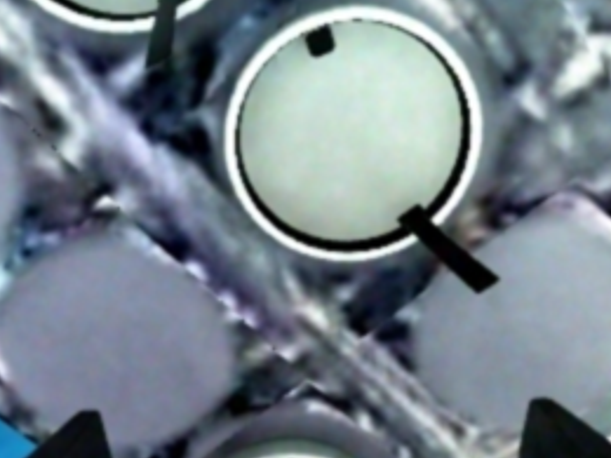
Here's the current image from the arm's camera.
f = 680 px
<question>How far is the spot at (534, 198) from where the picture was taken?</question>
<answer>6 inches</answer>
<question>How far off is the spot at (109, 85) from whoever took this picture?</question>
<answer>5 inches</answer>
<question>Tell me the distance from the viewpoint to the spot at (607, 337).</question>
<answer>6 inches</answer>
